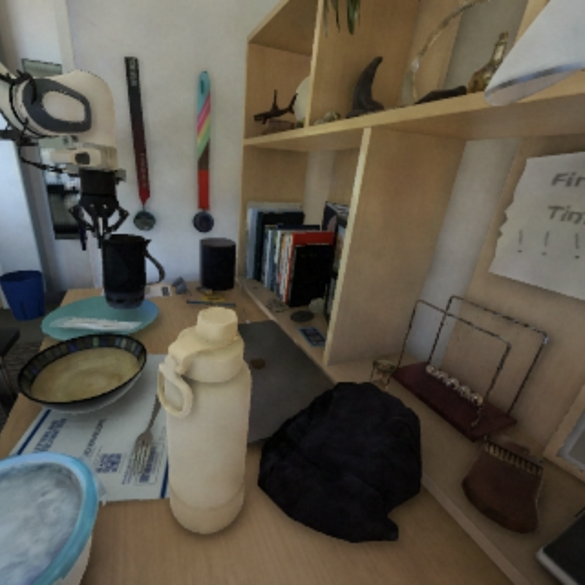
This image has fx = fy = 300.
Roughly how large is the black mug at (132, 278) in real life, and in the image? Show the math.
Real size ~ 20.1 cm
Edges: (132, 234), (132, 308)
Size in the image = 308 - 234 = 74 px
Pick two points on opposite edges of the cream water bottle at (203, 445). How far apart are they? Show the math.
Real size ~ 8.4 cm
Edges: (168, 443), (246, 448)
Size in the image = sqrt((246 - 168)**2 + (448 - 443)**2) = 78 px
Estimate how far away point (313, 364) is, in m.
0.64
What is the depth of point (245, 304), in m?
0.94
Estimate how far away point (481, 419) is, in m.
0.50
